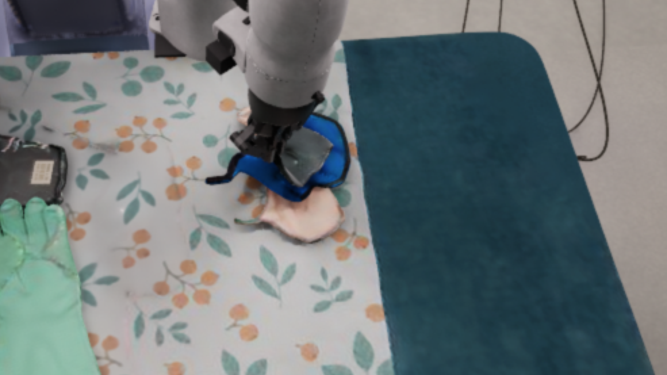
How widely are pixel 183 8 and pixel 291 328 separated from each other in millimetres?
468

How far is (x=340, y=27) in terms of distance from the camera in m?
0.588

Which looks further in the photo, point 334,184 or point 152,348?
point 334,184

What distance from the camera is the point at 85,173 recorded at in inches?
34.46

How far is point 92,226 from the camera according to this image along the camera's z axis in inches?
33.14

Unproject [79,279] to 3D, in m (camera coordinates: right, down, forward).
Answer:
(-0.319, 0.116, 0.803)

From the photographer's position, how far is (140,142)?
90.8 cm

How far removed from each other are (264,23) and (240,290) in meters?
0.381

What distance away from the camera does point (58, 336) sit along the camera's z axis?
76.6 centimetres

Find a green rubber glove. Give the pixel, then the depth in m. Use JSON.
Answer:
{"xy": [34, 257], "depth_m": 0.806}

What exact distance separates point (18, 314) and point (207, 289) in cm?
23.0

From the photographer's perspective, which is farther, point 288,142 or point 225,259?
point 288,142

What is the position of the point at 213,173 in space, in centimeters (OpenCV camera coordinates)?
(-16.7, -1.9, 89.9)

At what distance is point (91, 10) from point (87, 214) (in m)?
0.444

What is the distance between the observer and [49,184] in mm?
848

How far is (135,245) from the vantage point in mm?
837

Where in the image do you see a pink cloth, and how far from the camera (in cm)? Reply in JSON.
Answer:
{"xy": [294, 219], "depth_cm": 87.3}

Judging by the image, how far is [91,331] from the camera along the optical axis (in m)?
0.780

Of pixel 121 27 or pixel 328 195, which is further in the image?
pixel 121 27
